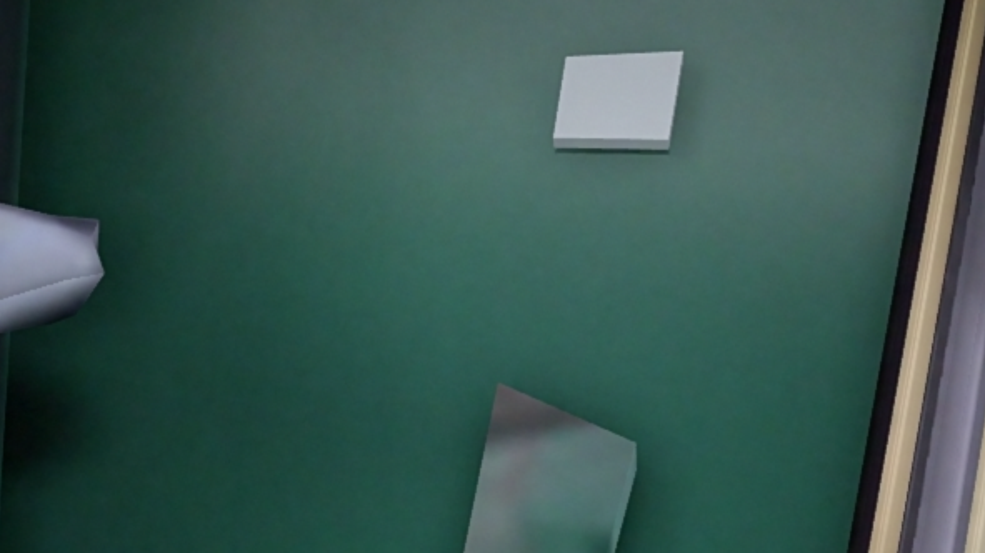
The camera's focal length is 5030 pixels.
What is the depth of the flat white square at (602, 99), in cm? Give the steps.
Real size ≈ 1.5 cm
Endpoints: (560, 98), (676, 101)
Size in the image = √((676 - 560)² + (101 - 98)²) = 116 px
Depth = focal length × real size / size in the image = 5030 × 1.5 / 116 = 65.0 cm
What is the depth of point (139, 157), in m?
0.638
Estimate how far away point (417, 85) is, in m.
0.646
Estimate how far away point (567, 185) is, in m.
0.633
